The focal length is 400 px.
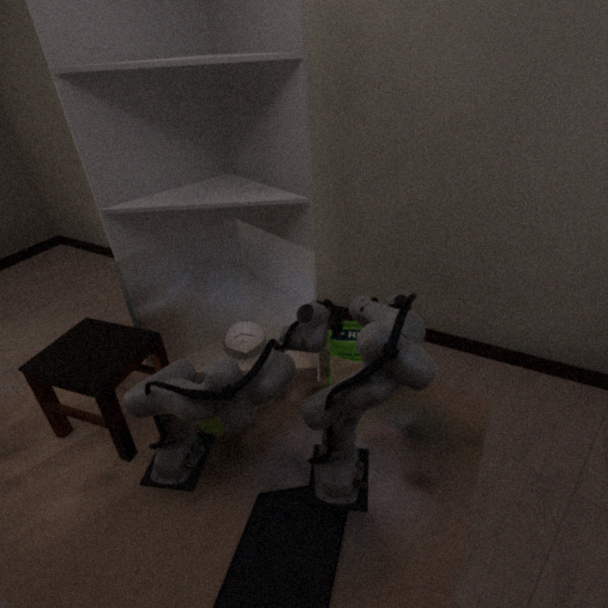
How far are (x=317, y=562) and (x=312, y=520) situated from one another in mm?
135

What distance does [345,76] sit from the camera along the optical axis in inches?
66.37

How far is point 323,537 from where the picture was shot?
1.375 meters

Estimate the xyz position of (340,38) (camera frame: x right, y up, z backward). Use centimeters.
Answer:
(14.8, 109.2, -161.7)

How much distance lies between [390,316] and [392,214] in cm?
92.1

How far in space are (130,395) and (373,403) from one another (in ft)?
2.565

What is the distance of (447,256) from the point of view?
1890 millimetres

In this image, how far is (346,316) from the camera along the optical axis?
2.371m

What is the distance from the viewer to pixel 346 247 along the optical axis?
2134mm

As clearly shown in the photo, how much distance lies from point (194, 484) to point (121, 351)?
1.953 feet

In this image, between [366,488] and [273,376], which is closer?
[273,376]

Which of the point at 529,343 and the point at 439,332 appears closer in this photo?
the point at 529,343

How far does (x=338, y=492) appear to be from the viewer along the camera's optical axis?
53.36 inches

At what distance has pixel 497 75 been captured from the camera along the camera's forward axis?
4.713 feet

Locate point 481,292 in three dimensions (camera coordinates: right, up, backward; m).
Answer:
(0.844, 0.054, -1.903)

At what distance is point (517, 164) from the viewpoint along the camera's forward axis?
1553 mm
